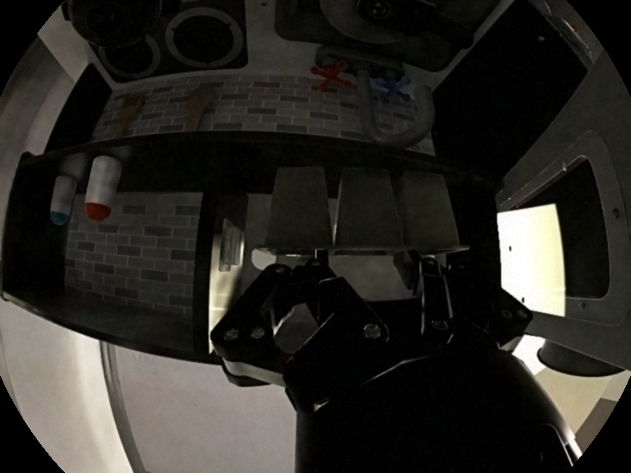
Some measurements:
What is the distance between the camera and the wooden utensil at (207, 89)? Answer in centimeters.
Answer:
The wooden utensil at (207, 89) sits about 28.6 centimeters away.
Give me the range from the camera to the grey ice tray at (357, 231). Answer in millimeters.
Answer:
137 millimeters.
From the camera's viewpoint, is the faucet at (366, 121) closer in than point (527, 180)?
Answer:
no
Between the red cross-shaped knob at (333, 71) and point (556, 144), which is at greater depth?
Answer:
It's the red cross-shaped knob at (333, 71).
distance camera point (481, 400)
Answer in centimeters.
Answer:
Somewhere near 2.7 centimeters.
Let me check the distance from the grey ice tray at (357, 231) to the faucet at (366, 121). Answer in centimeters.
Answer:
They're about 17.2 centimeters apart.
